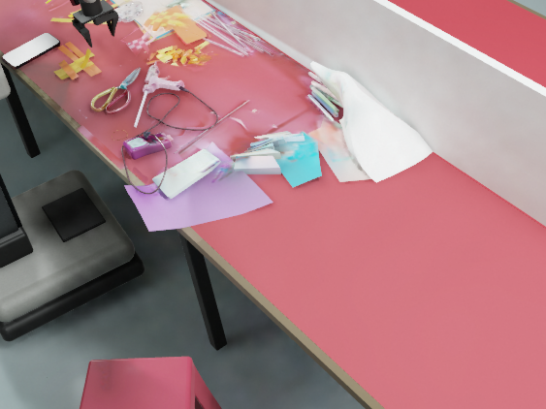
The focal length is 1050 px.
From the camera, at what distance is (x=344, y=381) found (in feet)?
6.961

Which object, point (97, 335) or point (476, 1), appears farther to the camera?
point (97, 335)

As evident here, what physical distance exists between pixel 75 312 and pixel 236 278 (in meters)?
1.145

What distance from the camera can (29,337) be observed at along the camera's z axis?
10.844 ft

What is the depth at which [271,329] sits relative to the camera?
3.194m

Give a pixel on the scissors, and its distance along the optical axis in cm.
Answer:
(133, 74), 296.7 cm

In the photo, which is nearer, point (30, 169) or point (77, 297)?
point (77, 297)

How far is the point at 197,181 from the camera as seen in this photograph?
2.617 m

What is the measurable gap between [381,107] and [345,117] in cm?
10.5

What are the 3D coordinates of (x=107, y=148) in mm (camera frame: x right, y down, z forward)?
(-435, -146, 2762)

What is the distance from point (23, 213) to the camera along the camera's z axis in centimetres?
343.4

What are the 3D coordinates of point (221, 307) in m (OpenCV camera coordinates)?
(-0.160, 0.321, 3.284)

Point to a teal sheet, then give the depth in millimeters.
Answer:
(299, 163), 2598 millimeters

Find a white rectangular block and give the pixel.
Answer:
(192, 173)

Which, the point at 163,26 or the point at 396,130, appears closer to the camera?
the point at 396,130

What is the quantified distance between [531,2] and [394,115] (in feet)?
6.193

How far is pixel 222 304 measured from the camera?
3.292 meters

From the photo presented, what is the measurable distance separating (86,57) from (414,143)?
1031 mm

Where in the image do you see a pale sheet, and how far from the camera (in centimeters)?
(325, 138), 266.6 centimeters

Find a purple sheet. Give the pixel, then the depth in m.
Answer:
(218, 192), 2.576 m

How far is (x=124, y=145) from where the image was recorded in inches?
106.63

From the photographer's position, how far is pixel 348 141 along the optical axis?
2.602m
